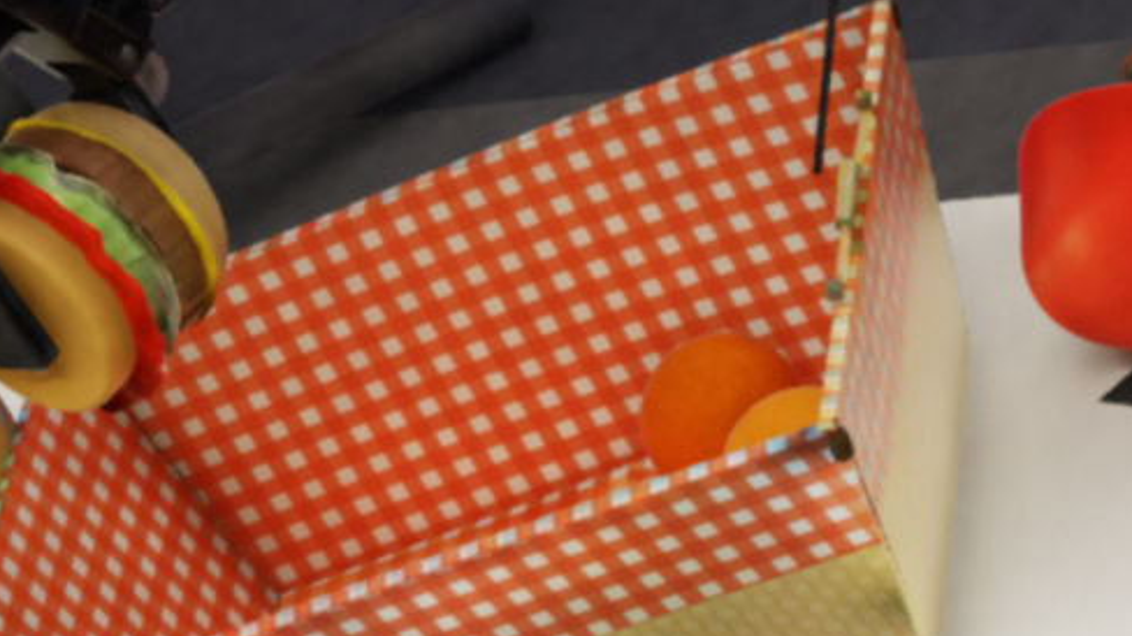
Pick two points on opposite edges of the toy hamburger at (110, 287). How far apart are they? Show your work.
Physical span ≈ 7.9 cm
Edge pixels: (110, 106), (110, 412)
Apparent span = 412 − 106 = 306 px
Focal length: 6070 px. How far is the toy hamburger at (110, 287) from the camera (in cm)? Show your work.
Distance = focal length × physical span / apparent span = 6070 × 7.9 / 306 = 156.7 cm
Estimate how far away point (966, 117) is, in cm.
326.5
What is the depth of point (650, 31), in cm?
349.7
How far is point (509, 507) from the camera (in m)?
1.68
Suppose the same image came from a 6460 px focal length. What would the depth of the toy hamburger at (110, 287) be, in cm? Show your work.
Distance = focal length × physical span / apparent span = 6460 × 7.9 / 306 = 166.8 cm
